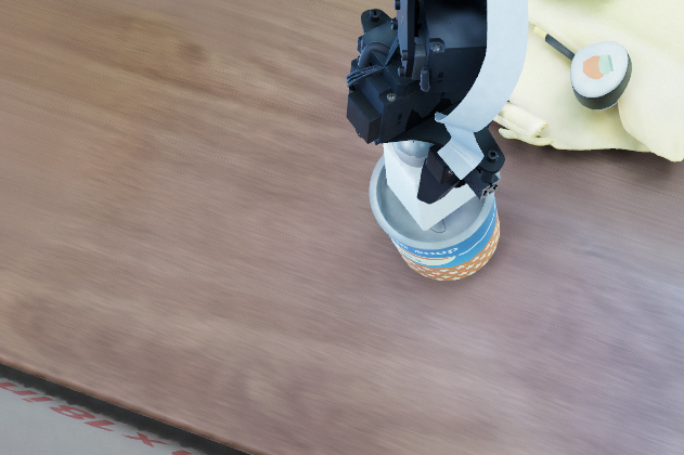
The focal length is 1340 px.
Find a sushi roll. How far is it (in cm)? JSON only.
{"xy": [606, 80], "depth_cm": 74.6}
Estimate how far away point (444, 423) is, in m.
0.749
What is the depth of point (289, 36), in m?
0.834
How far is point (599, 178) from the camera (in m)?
0.779
